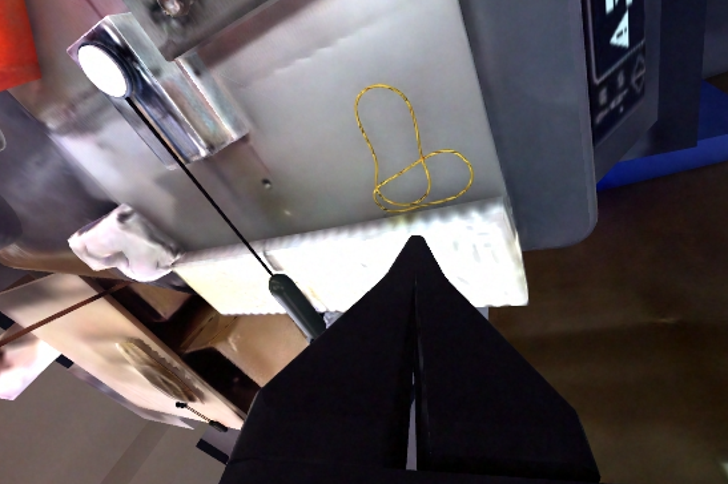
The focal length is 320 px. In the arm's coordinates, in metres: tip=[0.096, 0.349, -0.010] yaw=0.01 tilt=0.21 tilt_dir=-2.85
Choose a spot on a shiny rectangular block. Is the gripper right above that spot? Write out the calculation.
Shiny rectangular block: at (184, 120)
Going straight down, the gripper lands at: (445, 154)
Error right in the picture ≈ -0.135 m
Error up in the picture ≈ 0.019 m
Picture right, in the arm's axes = (cos(yaw), sin(yaw)) = (cos(0.01), sin(0.01)) = (1.000, 0.010)
Picture up, in the arm's axes = (-sin(yaw), cos(yaw)) = (-0.010, 1.000)
Move = error right · picture right + error up · picture up = -0.135 · (1.000, 0.010) + 0.019 · (-0.010, 1.000) = (-0.135, 0.018) m
New position = tip + move = (0.096, 0.349) + (-0.135, 0.018) = (-0.039, 0.367) m
Length of the move = √((-0.135)² + 0.018²) = 0.136 m
Lined up (within 0.02 m)? 0.136 ≥ 0.02, so no
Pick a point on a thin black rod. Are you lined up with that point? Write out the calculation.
Thin black rod: at (282, 289)
Going straight down, the gripper lands at: (445, 154)
Error right in the picture ≈ -0.108 m
Error up in the picture ≈ -0.106 m
Picture right, in the arm's axes = (cos(yaw), sin(yaw)) = (cos(0.01), sin(0.01)) = (1.000, 0.010)
Picture up, in the arm's axes = (-sin(yaw), cos(yaw)) = (-0.010, 1.000)
Move = error right · picture right + error up · picture up = -0.108 · (1.000, 0.010) + (-0.106) · (-0.010, 1.000) = (-0.107, -0.107) m
New position = tip + move = (0.096, 0.349) + (-0.107, -0.107) = (-0.011, 0.242) m
Length of the move = √((-0.107)² + (-0.107)²) = 0.151 m
Lined up (within 0.02 m)? 0.151 ≥ 0.02, so no
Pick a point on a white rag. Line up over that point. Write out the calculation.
White rag: at (136, 245)
Going straight down, the gripper lands at: (445, 154)
Error right in the picture ≈ -0.255 m
Error up in the picture ≈ -0.105 m
Picture right, in the arm's axes = (cos(yaw), sin(yaw)) = (cos(0.01), sin(0.01)) = (1.000, 0.010)
Picture up, in the arm's axes = (-sin(yaw), cos(yaw)) = (-0.010, 1.000)
Move = error right · picture right + error up · picture up = -0.255 · (1.000, 0.010) + (-0.105) · (-0.010, 1.000) = (-0.254, -0.108) m
New position = tip + move = (0.096, 0.349) + (-0.254, -0.108) = (-0.158, 0.241) m
Length of the move = √((-0.254)² + (-0.108)²) = 0.276 m
Lined up before moving (within 0.02 m)? 0.276 ≥ 0.02, so no
